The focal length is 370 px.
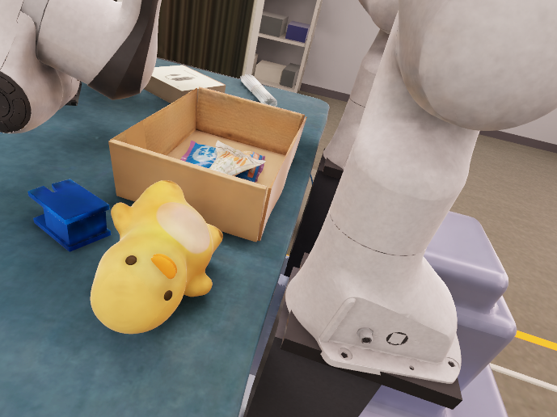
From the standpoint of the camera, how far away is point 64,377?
340mm

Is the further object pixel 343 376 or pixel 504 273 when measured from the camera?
pixel 504 273

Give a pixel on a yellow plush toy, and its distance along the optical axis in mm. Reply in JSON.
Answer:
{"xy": [158, 243], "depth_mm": 365}

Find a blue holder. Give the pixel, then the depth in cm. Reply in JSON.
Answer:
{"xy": [83, 223], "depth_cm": 48.1}

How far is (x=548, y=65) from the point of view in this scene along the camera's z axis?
216 millimetres

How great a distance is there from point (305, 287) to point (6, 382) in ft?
1.077

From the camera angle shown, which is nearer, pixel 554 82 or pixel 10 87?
pixel 554 82

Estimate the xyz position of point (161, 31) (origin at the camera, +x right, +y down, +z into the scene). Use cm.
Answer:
(-47.6, -70.6, 147.9)

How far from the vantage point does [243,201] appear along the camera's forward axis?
1.828ft

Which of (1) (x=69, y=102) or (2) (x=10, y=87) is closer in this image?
(2) (x=10, y=87)

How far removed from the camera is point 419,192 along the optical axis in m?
0.343

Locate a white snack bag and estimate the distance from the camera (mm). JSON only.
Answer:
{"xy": [228, 160], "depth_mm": 696}

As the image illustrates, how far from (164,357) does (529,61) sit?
392mm

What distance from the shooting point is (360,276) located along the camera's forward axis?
39.7cm

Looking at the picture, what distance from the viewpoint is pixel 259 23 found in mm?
1539

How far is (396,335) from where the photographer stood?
1.396 ft

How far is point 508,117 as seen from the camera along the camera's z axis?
0.790ft

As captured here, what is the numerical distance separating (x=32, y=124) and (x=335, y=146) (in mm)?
632

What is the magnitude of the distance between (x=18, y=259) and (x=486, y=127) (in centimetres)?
52.2

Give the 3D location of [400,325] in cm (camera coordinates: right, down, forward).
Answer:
(13.1, 12.9, 41.5)
